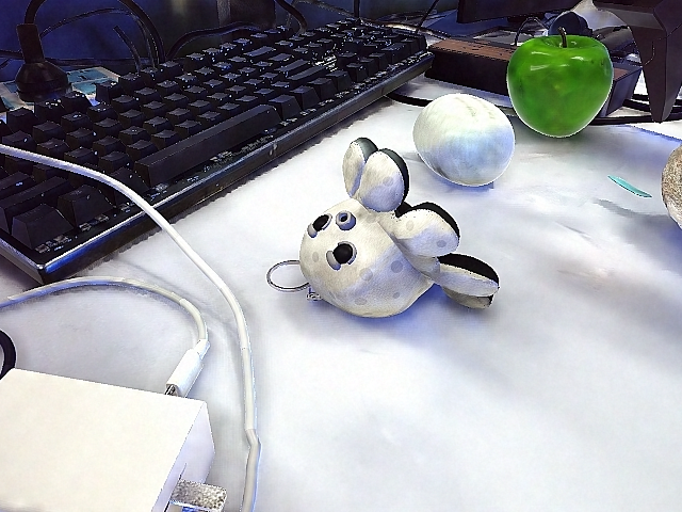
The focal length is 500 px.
- The black cables @ (x=5, y=369) — depth? [inches] Digits only.
= 7.6
- Which one is deeper in the image, the green apple @ (x=577, y=75) or the black keyboard @ (x=162, y=140)?
= green apple
- What depth would a depth sensor at the camera report for the white ovoid @ (x=474, y=144)? [inches] Digits only.
= 12.5
